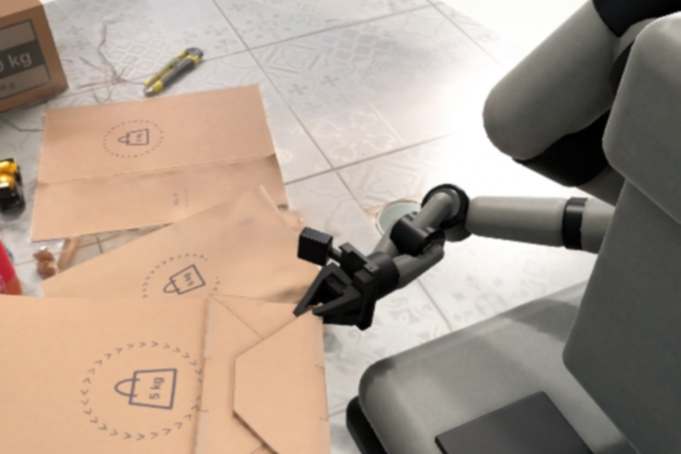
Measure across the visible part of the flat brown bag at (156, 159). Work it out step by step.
Actual span ≈ 48.7 cm
Edge pixels: (37, 176), (273, 143)
Span in the image = sqrt((273 - 37)^2 + (176 - 143)^2) = 238 px
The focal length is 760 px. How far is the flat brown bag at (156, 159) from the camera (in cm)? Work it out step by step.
Distance from the camera = focal length * actual span / span in the image = 760 * 48.7 / 238 = 155.5 cm
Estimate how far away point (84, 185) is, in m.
1.518
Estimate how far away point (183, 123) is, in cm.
164.7
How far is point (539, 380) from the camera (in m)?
0.910
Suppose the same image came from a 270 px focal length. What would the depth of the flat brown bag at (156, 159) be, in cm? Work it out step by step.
Distance from the camera = focal length * actual span / span in the image = 270 * 48.7 / 238 = 55.2 cm
